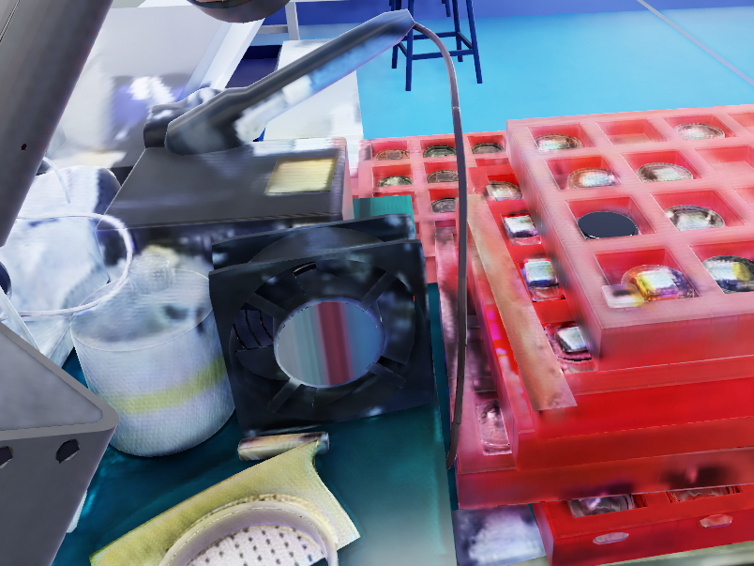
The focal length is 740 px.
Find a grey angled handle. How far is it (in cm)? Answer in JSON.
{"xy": [222, 129], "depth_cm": 54.1}
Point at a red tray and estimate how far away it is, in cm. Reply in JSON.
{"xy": [642, 525], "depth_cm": 50.1}
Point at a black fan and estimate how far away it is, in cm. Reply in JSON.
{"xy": [339, 363], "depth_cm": 44.3}
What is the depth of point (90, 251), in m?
0.46
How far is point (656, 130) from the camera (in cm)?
73.1
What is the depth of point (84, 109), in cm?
67.6
